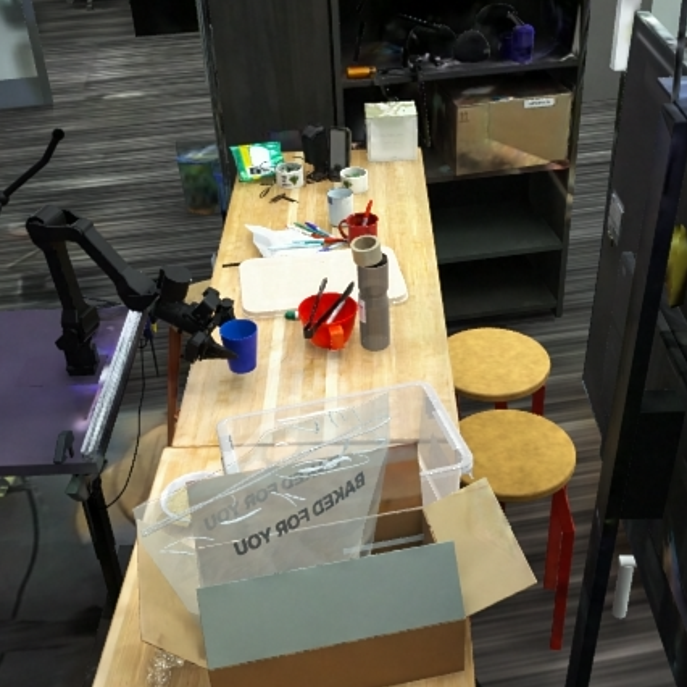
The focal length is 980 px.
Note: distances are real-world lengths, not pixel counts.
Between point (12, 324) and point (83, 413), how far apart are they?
0.463 metres

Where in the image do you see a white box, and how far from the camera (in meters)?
(400, 131), 3.087 meters

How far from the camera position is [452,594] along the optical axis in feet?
4.732

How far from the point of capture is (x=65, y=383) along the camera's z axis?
2.282m

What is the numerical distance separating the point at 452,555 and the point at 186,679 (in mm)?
463

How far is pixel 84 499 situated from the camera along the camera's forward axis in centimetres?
210.3

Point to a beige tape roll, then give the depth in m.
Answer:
(362, 244), 2.151 m

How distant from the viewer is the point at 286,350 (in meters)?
2.277

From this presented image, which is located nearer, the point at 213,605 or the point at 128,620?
the point at 213,605

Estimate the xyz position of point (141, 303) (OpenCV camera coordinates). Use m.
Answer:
(-0.432, -0.084, 2.101)

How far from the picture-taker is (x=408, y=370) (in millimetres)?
2189

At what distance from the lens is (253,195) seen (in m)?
2.977

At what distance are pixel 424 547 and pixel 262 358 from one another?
0.911 meters

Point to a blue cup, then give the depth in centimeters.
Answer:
[241,337], 215.4 centimeters

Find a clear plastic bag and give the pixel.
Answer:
(239, 531)

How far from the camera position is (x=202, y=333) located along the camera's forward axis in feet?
6.779

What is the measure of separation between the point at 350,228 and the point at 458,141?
3.715 feet

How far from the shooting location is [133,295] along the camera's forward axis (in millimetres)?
2100

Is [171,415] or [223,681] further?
[171,415]

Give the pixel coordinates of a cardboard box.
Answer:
(284,626)

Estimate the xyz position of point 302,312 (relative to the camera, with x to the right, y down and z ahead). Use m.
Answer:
(-0.096, -0.074, 2.303)

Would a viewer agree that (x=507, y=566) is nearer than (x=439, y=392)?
Yes

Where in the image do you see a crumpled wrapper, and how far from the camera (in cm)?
(158, 666), 150.5 cm
